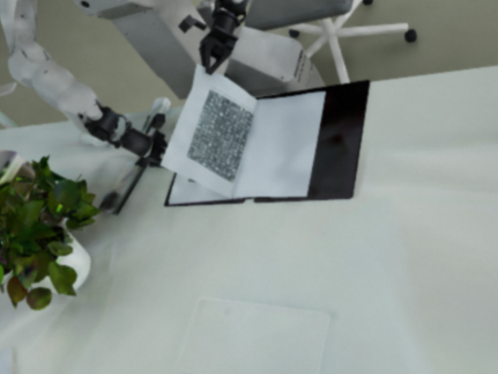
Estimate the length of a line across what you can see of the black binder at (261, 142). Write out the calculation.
Physical span ~ 42.0 cm
Endpoints: (172, 134), (359, 152)
Span in the image = sqrt((359 - 172)**2 + (152 - 134)**2) = 188 px
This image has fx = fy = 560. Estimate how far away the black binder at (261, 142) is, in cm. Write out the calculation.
Distance = focal length * physical span / span in the image = 560 * 42.0 / 188 = 125.1 cm
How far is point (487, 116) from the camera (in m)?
1.09
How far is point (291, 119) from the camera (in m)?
1.34
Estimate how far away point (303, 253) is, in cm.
112.4
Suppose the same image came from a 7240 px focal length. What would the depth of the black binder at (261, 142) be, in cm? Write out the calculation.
Distance = focal length * physical span / span in the image = 7240 * 42.0 / 188 = 1617.4 cm
